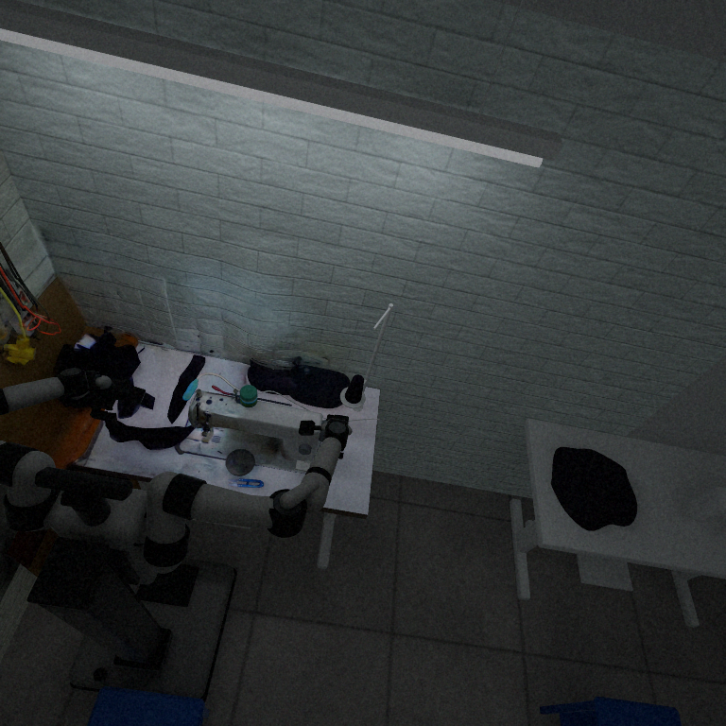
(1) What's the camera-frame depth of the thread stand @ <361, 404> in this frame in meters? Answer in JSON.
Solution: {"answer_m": 1.72}
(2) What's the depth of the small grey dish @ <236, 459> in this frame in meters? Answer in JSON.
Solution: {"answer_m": 1.72}
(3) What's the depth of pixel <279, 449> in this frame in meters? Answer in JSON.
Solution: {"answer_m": 1.77}
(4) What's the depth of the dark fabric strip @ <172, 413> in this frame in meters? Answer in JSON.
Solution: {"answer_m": 1.77}
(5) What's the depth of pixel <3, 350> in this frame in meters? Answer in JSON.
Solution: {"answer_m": 1.51}
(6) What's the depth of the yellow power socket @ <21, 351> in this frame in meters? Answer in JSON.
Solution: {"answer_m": 1.50}
